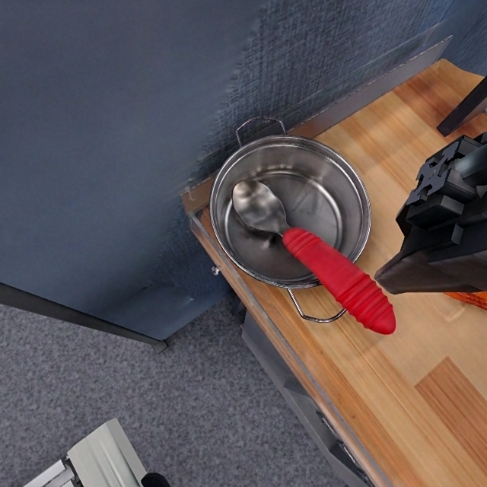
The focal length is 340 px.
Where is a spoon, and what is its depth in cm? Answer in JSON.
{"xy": [341, 270], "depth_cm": 18.7}
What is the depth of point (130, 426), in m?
0.72
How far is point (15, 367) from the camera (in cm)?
75.4
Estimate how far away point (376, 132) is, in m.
0.27
